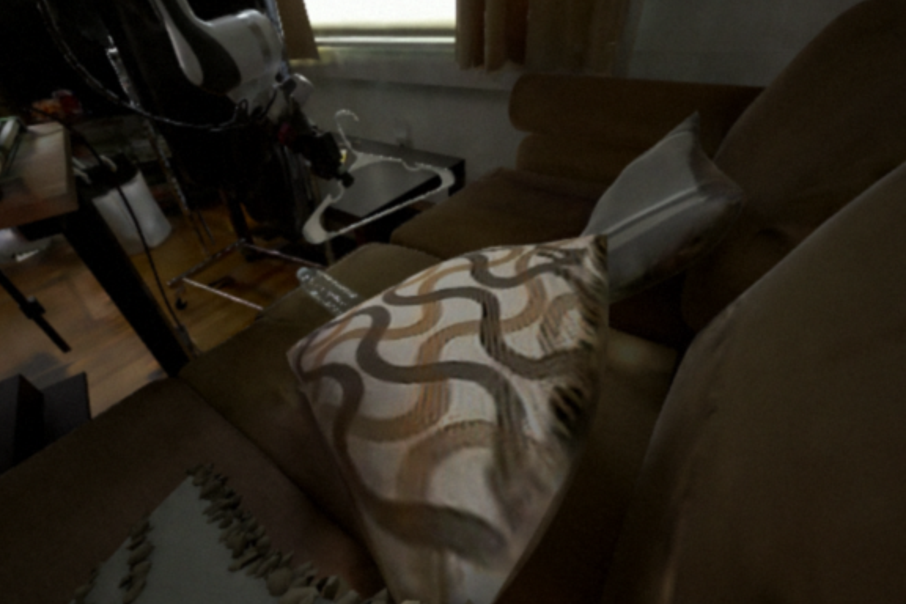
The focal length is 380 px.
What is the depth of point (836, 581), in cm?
15.6
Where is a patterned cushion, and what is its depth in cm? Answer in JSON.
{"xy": [460, 464], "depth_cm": 27.6}
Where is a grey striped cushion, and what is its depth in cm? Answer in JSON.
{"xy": [686, 200], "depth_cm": 59.1}
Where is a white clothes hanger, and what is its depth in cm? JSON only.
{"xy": [310, 235], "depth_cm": 71.9}
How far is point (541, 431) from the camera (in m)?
0.283
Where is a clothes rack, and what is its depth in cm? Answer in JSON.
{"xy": [150, 134], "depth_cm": 125.4}
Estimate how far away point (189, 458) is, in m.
0.533
